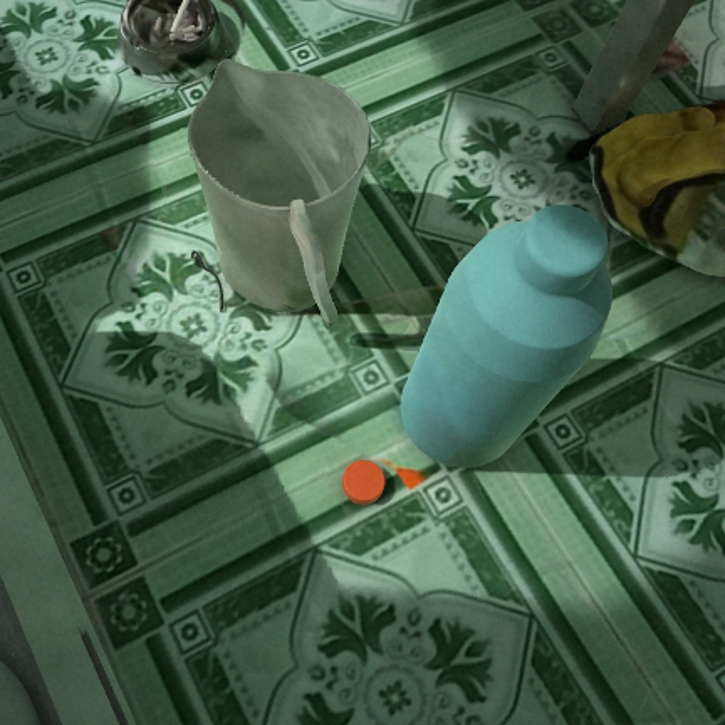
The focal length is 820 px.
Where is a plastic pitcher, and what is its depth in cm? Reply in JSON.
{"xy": [276, 237], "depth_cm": 53.5}
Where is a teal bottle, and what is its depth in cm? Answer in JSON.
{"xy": [532, 272], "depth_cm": 39.3}
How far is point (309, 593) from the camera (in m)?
0.559
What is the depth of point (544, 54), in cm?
75.5
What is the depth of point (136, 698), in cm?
53.0
